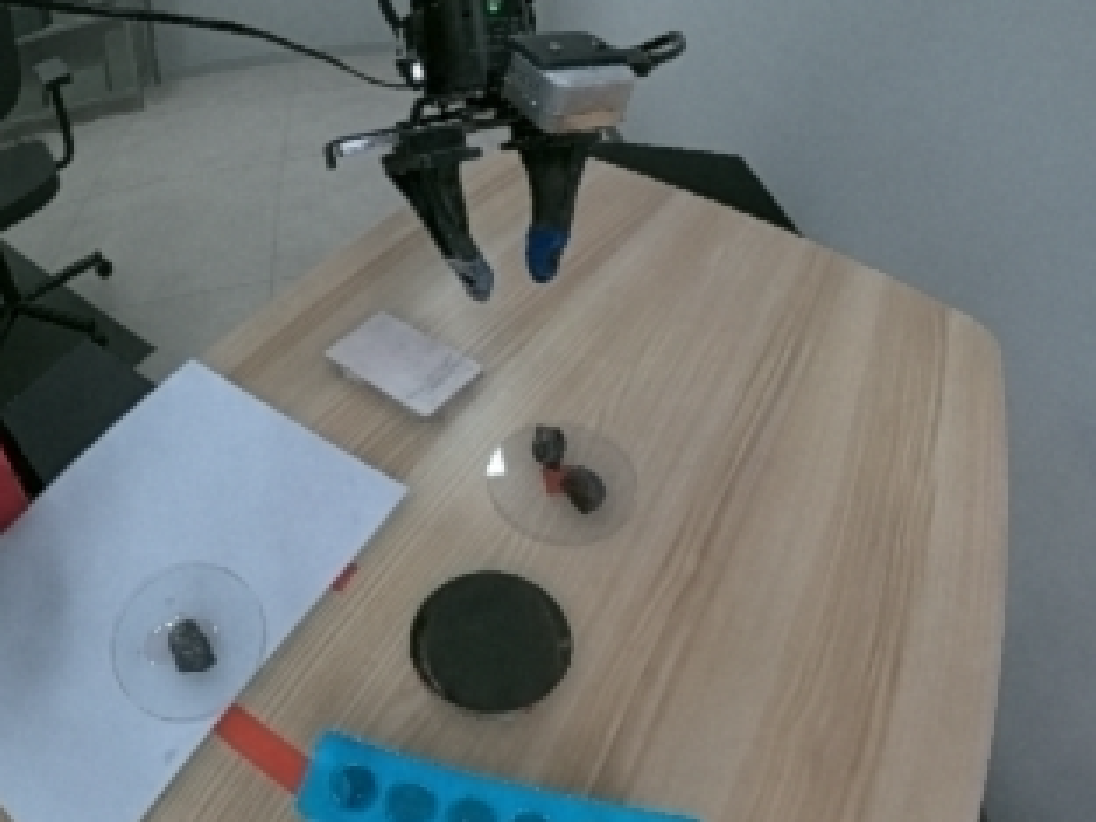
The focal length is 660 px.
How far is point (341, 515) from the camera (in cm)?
36.5
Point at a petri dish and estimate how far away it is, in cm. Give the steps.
Pixel: (495, 659)
Edges: (406, 641), (577, 641)
Size in pixels = 577 − 406 = 171 px
Actual size ≈ 8.9 cm
Distance from the camera = focal length × actual size ÷ size in pixels = 660 × 8.9 ÷ 171 = 34.4 cm
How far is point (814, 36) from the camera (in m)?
1.20
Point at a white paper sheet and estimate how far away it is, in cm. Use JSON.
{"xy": [61, 564], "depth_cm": 30.6}
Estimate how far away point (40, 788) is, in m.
0.23
